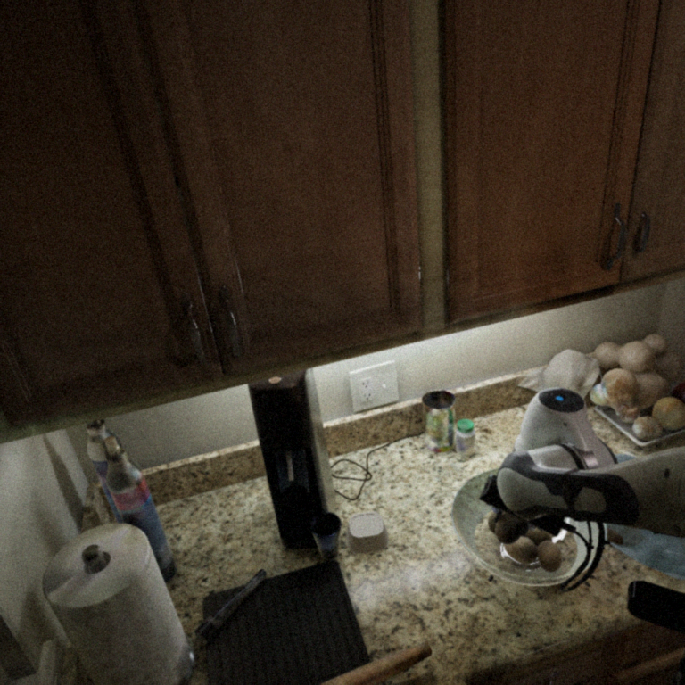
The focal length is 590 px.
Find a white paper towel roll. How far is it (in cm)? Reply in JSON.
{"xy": [141, 622], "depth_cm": 93.0}
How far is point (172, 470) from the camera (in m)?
1.419
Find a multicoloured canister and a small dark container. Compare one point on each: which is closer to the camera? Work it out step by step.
Multicoloured canister: pixel (439, 421), depth ~ 145.8 cm
Small dark container: pixel (320, 533), depth ~ 127.2 cm
Compare the depths: 127.2 < 145.8
Closer to the camera: small dark container
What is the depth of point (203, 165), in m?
0.818
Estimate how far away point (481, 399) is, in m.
1.589
